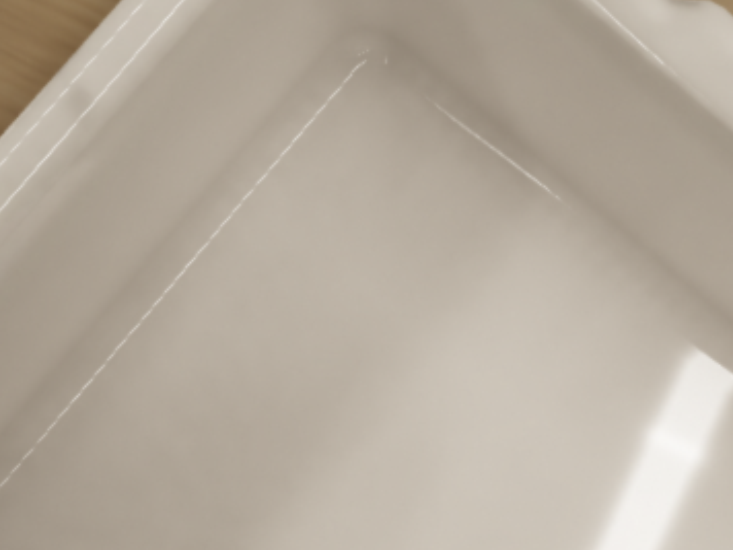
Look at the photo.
Out of the spot at pixel (x=248, y=441) and the spot at pixel (x=15, y=338), the one further from the camera is the spot at pixel (x=248, y=441).
The spot at pixel (x=429, y=513) lies at roughly 31.8 centimeters from the camera.
Relative to the camera, the spot at pixel (x=524, y=505) sits at a depth of 32.0 centimeters.
